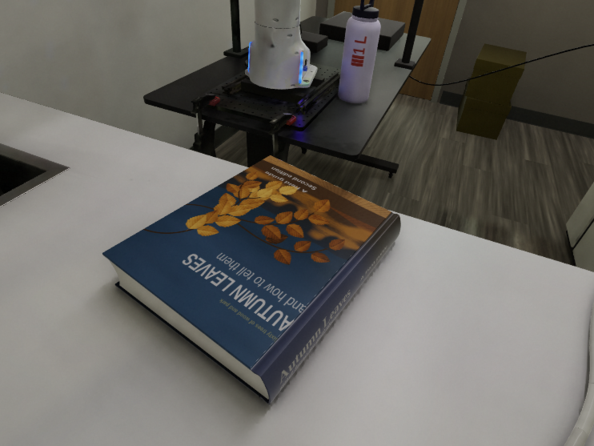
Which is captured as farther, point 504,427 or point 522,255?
point 522,255

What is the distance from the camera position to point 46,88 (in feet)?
4.12

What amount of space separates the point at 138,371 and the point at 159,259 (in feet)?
0.31

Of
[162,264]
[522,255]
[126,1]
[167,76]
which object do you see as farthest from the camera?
[167,76]

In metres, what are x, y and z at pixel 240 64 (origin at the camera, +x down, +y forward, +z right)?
(-0.520, 1.224, -0.180)

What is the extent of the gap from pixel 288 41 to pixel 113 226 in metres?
0.66

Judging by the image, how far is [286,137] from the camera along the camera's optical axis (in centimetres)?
87.3

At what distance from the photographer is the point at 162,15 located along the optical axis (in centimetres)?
158.6

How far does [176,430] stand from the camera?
28.6cm

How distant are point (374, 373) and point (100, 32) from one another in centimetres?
151.5

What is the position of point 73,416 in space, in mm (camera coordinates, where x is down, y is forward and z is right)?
(141, 292, -163)

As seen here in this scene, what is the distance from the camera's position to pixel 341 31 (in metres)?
1.48

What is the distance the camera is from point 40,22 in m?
1.17

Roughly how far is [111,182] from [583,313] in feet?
1.90

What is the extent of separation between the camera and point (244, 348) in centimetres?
28.7

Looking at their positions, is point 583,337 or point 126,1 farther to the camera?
point 126,1

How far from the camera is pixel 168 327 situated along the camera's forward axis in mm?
350
